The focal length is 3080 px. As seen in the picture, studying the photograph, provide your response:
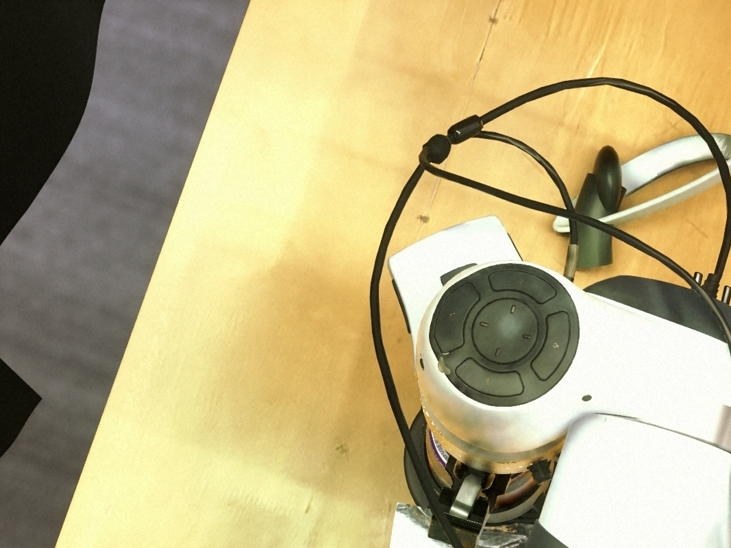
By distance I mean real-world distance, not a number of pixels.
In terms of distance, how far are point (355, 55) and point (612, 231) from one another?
0.49 meters

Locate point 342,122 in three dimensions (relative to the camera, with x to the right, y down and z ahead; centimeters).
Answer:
(-1.4, -9.5, 193.8)

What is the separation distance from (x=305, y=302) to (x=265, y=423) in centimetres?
8.0

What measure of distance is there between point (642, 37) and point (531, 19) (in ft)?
0.23

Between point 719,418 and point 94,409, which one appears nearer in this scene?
point 719,418

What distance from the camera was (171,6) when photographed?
2848mm

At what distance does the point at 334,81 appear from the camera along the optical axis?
1943mm

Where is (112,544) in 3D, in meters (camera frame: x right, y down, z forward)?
(-0.156, 0.167, 1.897)

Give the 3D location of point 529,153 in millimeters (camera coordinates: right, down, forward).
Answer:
(88, -65, 1655)

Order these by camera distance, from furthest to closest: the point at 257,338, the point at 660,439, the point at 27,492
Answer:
the point at 27,492
the point at 257,338
the point at 660,439

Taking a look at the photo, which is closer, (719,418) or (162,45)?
(719,418)

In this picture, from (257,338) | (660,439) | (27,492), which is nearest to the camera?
(660,439)

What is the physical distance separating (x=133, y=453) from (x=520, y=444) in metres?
0.47

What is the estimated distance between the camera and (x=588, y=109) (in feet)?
6.34

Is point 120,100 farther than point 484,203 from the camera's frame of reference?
Yes

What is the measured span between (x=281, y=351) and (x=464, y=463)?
1.103 feet

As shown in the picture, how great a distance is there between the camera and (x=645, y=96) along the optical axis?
1.93 meters

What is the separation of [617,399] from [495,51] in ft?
1.76

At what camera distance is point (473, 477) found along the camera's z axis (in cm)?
166.8

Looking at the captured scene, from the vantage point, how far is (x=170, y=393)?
1.91 m

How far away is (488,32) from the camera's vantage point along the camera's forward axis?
1.95 metres

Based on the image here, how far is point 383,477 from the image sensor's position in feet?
6.22

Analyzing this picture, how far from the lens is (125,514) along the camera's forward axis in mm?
1900
